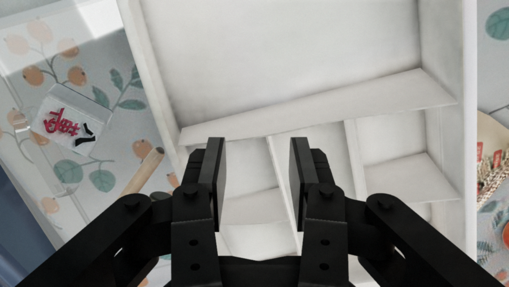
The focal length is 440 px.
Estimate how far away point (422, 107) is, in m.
0.215
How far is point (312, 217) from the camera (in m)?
0.135
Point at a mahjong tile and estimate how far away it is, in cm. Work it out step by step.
Position in the image: (55, 114)
Edges: (58, 143), (83, 95)
Apparent size = √((83 - 58)² + (143 - 95)²) = 54 px
True size ≈ 3.8 cm
Depth = focal length × true size / apparent size = 440 × 3.8 / 54 = 31.0 cm
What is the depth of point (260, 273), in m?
0.116
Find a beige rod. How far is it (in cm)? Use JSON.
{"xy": [144, 172], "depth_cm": 33.3}
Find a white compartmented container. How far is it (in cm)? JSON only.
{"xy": [418, 181], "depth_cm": 25.9}
